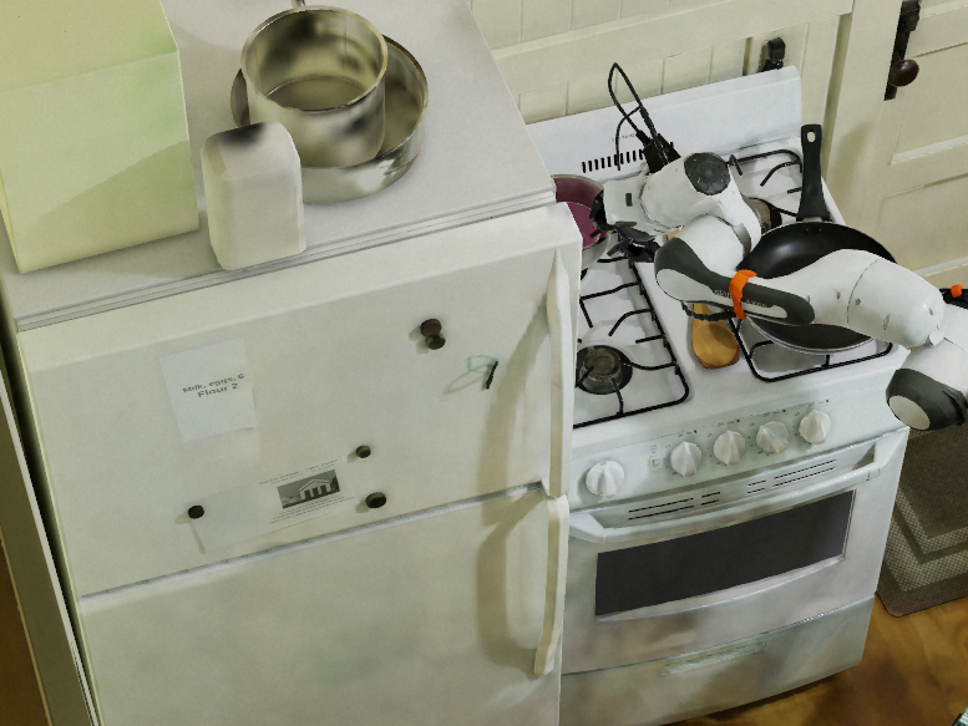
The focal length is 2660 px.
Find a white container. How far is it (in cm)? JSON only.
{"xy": [236, 160], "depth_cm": 325.1}
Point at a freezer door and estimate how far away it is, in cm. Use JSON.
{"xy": [272, 411], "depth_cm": 350.3}
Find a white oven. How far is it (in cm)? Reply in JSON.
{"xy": [633, 706], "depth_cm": 472.7}
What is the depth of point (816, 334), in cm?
417.3
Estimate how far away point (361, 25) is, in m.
3.428
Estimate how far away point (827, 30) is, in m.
4.419
